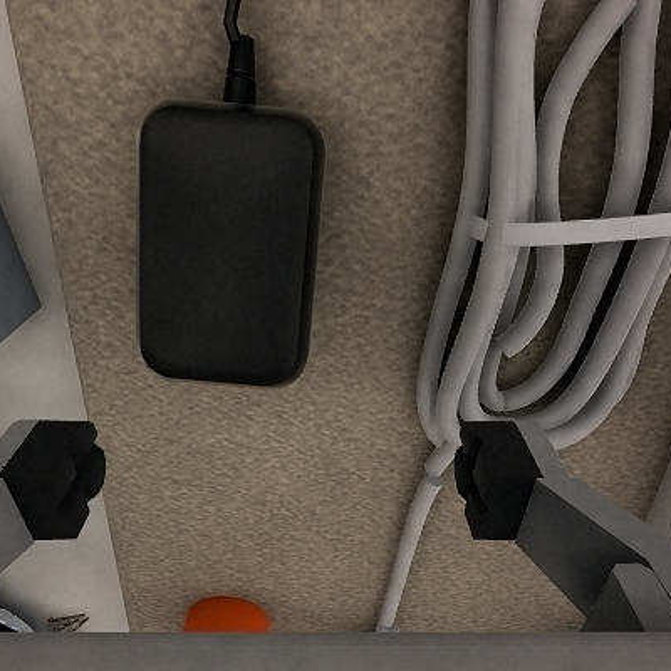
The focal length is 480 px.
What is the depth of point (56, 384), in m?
0.26
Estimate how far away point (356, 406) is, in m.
0.20
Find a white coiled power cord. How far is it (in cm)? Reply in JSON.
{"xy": [517, 227], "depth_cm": 13.2}
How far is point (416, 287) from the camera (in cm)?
16.9
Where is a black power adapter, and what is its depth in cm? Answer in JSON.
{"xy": [205, 212], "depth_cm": 12.2}
